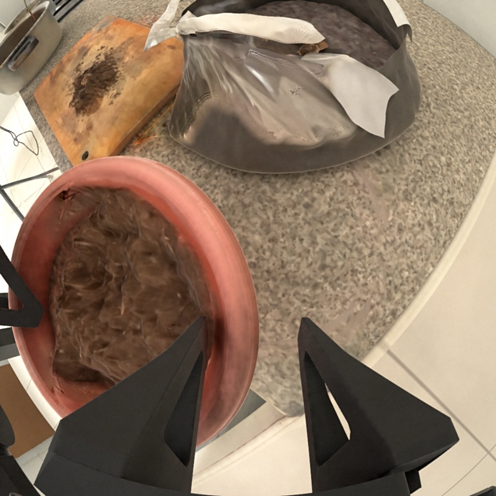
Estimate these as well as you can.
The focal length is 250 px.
remaining TCP advance to the surface at x=278, y=12	22.0 cm
remaining TCP advance to the surface at x=175, y=307	2.2 cm
remaining TCP advance to the surface at x=63, y=255	3.9 cm
the surface at x=278, y=12 lateral position vs fingertips	3.2 cm right
